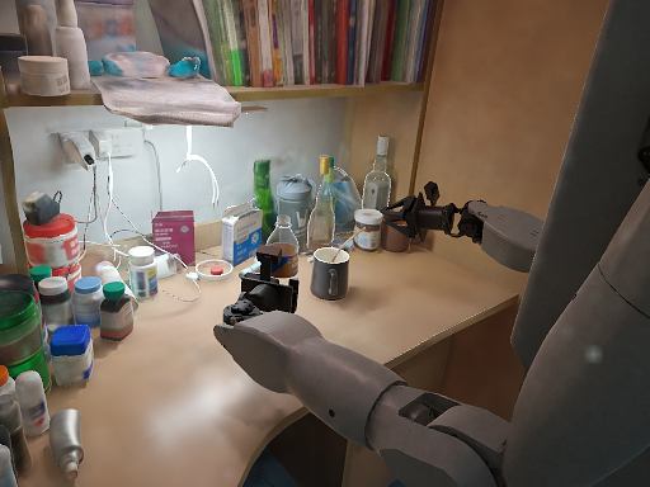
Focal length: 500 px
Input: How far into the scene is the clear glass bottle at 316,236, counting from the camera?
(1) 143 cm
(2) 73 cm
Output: 1
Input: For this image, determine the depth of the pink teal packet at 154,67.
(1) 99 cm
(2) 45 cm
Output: 1
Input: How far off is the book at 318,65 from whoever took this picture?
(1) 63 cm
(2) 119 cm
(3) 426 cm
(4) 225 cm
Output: 2
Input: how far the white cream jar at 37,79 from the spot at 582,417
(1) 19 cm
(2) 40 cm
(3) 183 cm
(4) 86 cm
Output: 4
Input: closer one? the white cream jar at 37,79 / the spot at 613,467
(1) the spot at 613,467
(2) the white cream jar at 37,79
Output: 1
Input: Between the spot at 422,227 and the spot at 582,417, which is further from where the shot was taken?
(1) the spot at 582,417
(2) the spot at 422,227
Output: 2
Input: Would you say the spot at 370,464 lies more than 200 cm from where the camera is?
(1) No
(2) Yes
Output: 1
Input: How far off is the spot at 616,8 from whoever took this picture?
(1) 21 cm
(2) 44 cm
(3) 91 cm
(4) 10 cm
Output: 2
